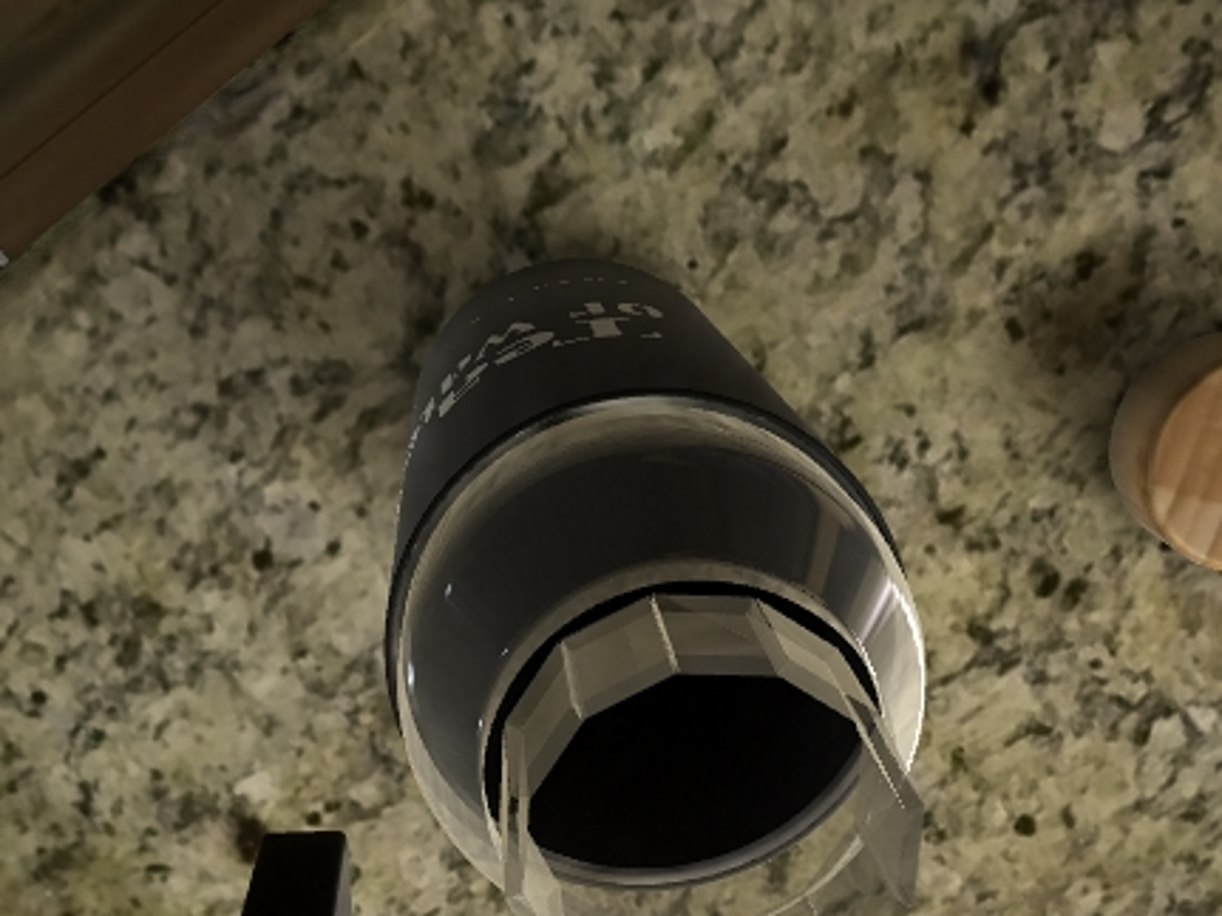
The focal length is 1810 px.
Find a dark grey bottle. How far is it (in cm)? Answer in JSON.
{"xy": [656, 798], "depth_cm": 28.2}
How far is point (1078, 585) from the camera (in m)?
0.42
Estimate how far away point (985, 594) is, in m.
0.42
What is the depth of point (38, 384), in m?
0.39
